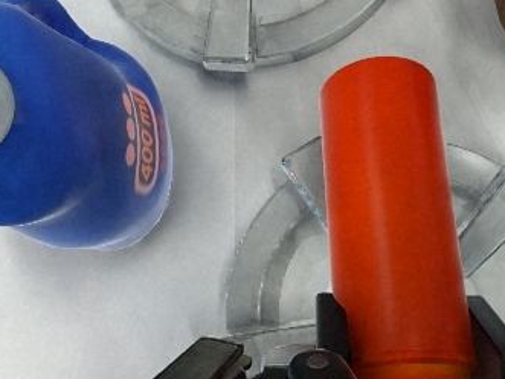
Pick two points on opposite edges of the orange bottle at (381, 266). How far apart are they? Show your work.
True size ≈ 3.3 cm
Edge pixels: (331, 274), (460, 255)
Size in pixels = sqrt((460 - 331)^2 + (274 - 255)^2) = 130 px
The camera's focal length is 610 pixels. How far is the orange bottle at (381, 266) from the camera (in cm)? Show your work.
Distance from the camera = focal length * true size / size in pixels = 610 * 3.3 / 130 = 15.5 cm
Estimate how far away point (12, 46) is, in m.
0.14
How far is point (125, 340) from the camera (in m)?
0.24
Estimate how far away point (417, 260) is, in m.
0.15
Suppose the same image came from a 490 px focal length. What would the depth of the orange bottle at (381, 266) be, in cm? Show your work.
Distance from the camera = focal length * true size / size in pixels = 490 * 3.3 / 130 = 12.4 cm
